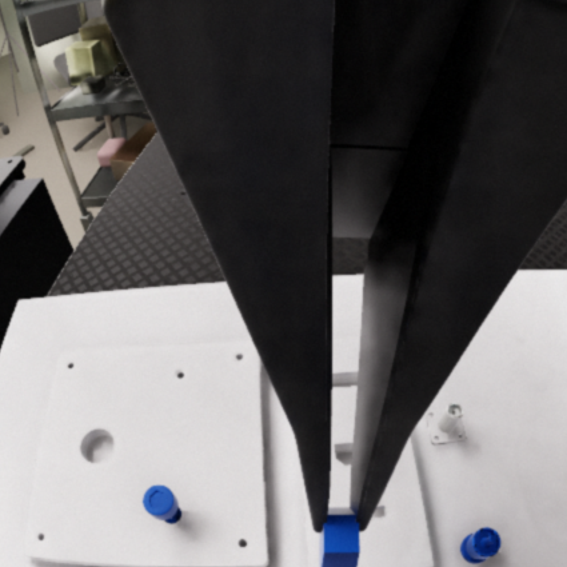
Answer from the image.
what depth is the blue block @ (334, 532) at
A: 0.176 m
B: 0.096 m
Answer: B
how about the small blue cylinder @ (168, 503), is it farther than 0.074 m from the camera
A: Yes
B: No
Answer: A
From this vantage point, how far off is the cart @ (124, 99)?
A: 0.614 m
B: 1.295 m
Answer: B
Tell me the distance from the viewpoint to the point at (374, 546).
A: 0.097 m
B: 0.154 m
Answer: B
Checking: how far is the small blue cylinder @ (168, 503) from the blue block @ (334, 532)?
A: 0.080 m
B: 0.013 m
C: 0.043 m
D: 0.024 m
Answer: A
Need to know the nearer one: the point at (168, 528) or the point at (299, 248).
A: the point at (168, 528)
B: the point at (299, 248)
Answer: B
